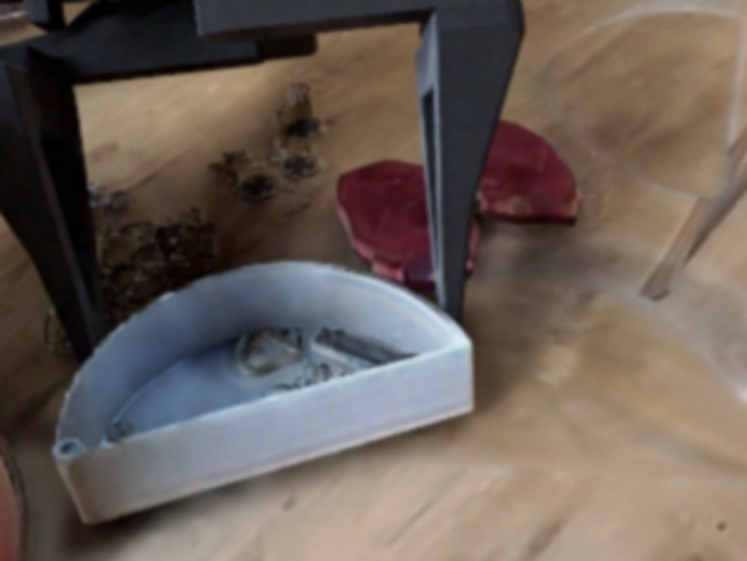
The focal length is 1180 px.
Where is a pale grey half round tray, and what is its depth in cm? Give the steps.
Position in the image: (149, 354)
Edges: (57, 428), (442, 312)
Size in the image = sqrt((442 - 57)^2 + (428 - 312)^2) = 402 px
True size ≈ 9.5 cm
Depth = focal length * true size / size in the image = 1180 * 9.5 / 402 = 27.9 cm
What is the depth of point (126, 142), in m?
0.395
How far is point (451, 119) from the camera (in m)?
0.267
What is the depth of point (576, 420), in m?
0.301
